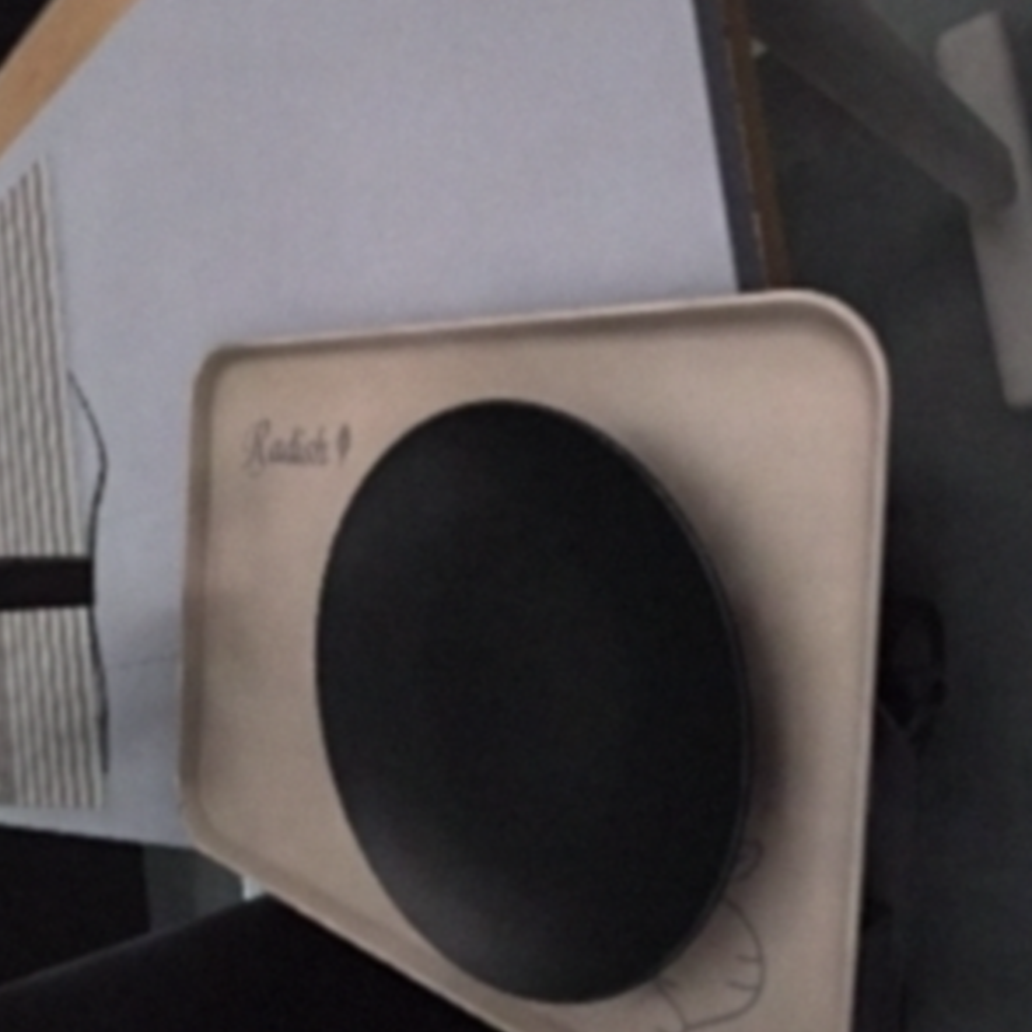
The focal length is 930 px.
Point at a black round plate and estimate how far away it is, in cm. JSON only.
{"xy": [477, 753], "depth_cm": 35.4}
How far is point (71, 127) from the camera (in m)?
0.619
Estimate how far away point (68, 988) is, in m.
0.437
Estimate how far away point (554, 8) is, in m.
0.343
